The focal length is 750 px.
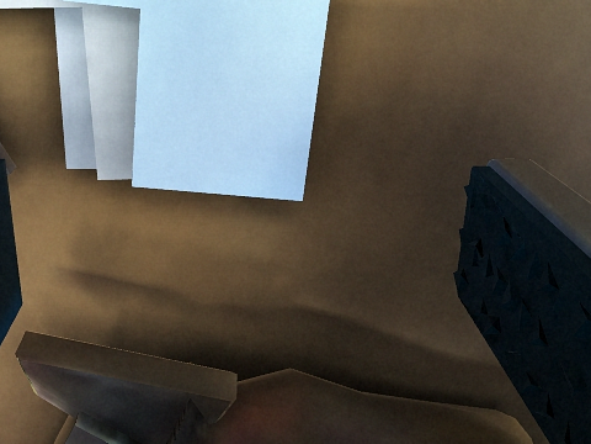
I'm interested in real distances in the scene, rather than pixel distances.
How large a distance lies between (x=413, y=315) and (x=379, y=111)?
5.8cm

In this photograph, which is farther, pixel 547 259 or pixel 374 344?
pixel 374 344

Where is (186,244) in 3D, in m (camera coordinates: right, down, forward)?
(-0.028, 0.006, 0.191)

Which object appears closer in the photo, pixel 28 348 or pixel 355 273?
pixel 28 348

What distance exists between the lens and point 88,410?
0.575 ft

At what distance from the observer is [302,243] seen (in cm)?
19.4

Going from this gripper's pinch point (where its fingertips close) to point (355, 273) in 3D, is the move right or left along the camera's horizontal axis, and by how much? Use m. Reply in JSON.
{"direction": "right", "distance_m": 0.023}

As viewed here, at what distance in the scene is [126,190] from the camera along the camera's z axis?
0.184 metres

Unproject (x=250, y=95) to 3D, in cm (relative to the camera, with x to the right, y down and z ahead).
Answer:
(-1.0, -2.7, 15.8)

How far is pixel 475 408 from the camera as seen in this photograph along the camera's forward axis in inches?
8.33

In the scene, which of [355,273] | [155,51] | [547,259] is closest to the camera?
[547,259]

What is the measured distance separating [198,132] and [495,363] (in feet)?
0.362

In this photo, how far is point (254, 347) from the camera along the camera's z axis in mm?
205

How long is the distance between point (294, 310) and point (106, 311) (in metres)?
0.050

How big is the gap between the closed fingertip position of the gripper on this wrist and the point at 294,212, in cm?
9.4

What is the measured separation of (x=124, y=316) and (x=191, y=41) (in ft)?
0.265

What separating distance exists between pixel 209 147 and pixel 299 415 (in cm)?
6.7

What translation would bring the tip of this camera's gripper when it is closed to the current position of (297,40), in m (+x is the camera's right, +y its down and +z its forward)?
(0.008, -0.039, 0.058)

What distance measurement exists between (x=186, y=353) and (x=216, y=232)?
37 millimetres

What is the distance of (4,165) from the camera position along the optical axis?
0.089 meters

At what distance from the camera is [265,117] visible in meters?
0.160

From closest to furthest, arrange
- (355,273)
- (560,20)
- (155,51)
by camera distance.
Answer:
(155,51) < (560,20) < (355,273)

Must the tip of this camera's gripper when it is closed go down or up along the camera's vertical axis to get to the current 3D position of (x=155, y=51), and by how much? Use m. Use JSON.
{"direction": "up", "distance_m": 0.037}

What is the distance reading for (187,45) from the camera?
0.501ft

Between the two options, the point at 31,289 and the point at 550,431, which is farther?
the point at 31,289

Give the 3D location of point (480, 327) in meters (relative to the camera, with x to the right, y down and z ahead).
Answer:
(0.022, 0.013, 0.091)

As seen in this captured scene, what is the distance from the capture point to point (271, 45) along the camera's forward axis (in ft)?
0.507
